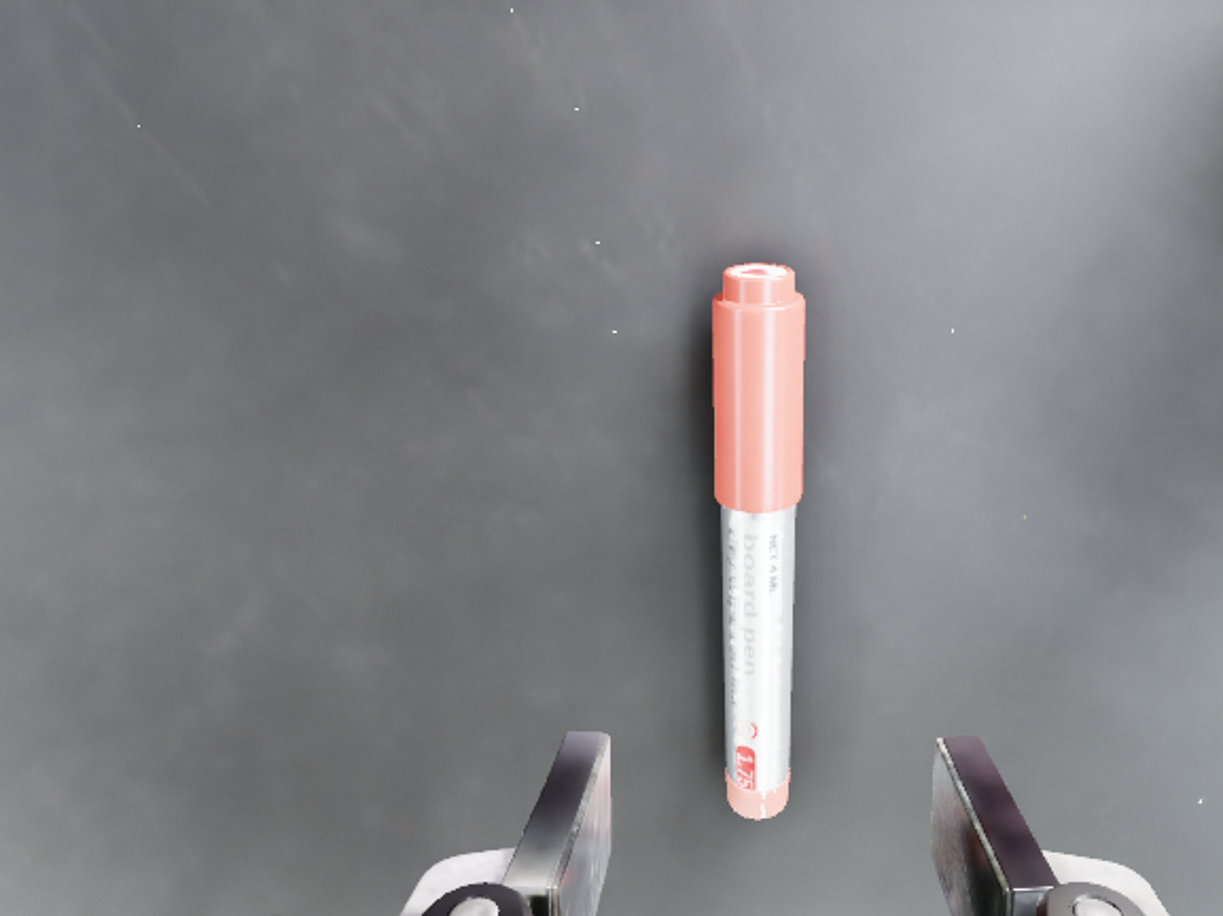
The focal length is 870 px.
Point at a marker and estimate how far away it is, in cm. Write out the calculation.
Pixel: (757, 749)
Opposite edges: (724, 661), (790, 661)
Size in pixels = 790 − 724 = 66 px
Actual size ≈ 1.6 cm
Depth = focal length × actual size / size in pixels = 870 × 1.6 / 66 = 21.1 cm
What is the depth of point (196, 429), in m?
0.194
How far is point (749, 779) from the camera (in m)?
0.220
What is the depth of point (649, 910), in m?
0.266
